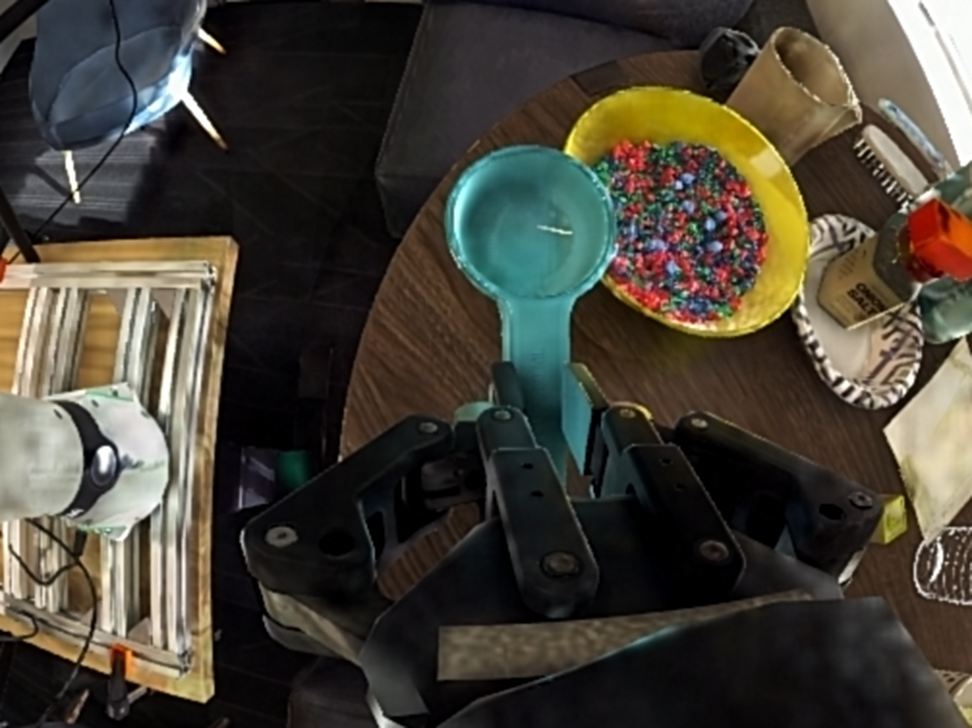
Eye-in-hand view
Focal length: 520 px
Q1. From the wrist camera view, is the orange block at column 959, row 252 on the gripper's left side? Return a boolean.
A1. false

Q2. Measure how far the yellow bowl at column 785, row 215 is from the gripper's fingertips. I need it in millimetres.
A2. 257 millimeters

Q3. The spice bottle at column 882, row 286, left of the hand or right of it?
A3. right

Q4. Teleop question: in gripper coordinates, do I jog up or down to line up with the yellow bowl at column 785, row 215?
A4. up

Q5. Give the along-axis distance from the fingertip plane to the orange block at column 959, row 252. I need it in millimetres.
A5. 52 millimeters

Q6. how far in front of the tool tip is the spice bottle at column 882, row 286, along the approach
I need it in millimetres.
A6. 106 millimeters

